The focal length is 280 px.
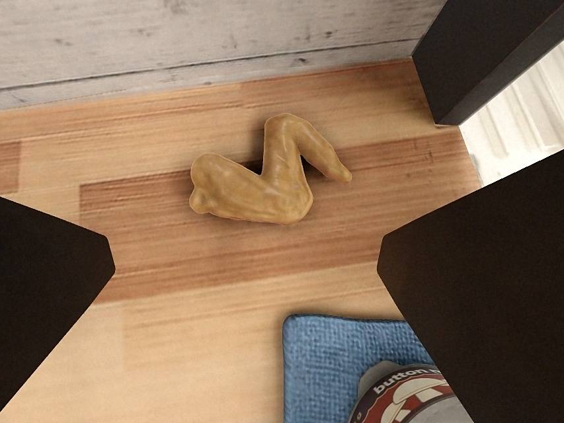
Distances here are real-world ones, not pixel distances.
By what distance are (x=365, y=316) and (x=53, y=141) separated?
0.181 metres

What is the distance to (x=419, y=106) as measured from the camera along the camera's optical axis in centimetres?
16.2

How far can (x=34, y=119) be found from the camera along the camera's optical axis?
14.6 cm

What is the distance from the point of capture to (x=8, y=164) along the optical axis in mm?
139

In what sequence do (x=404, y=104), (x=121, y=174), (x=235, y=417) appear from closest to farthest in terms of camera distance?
(x=235, y=417), (x=121, y=174), (x=404, y=104)

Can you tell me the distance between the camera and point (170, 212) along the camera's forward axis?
0.138m

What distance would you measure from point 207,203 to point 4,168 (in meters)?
0.113

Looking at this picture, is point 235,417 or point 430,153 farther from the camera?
point 430,153

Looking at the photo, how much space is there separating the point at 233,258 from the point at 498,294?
10.7 centimetres

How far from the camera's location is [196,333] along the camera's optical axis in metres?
0.125

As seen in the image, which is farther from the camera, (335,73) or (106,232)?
(335,73)

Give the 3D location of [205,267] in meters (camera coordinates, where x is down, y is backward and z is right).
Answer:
(0.026, -0.133, -0.036)

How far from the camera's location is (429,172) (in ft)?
0.500

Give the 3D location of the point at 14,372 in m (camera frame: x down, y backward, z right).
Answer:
(0.028, -0.046, -0.046)

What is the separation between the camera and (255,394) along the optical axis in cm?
12.1

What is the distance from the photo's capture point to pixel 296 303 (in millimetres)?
131

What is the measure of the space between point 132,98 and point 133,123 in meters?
0.016
